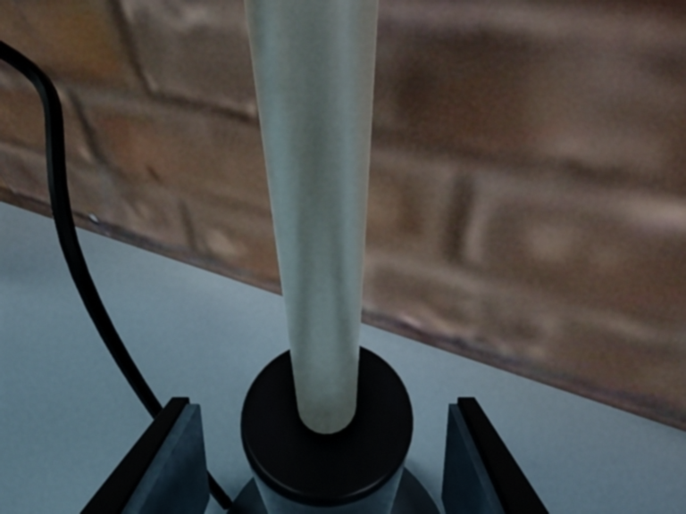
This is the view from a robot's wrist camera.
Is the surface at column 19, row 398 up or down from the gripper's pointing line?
down
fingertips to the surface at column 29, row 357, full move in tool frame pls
17.8 cm left, 4.6 cm down, 12.9 cm forward
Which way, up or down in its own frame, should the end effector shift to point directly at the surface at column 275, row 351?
down
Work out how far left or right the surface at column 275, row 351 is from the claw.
3.5 cm left
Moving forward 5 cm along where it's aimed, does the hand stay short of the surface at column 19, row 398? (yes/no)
yes
